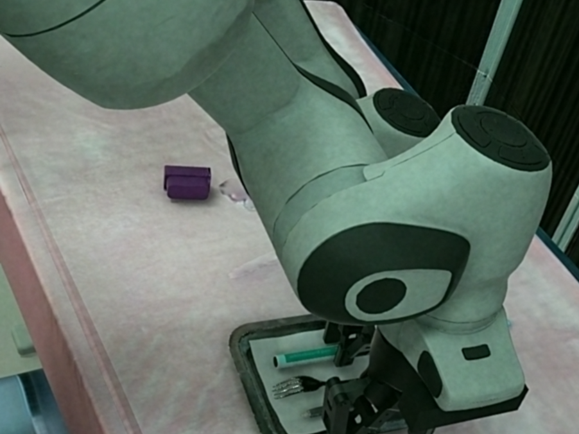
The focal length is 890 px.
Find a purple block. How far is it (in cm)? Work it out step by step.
Position in the image: (194, 187)
Edges: (163, 181), (210, 184)
Size in pixels = √((210 − 163)² + (184 − 181)²) = 47 px
Actual size ≈ 6.4 cm
Distance from the camera = focal length × actual size / size in pixels = 890 × 6.4 / 47 = 121.2 cm
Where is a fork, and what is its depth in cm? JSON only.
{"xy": [304, 381], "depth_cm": 101.5}
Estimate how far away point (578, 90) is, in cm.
163.2
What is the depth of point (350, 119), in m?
0.59
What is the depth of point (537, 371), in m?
1.12
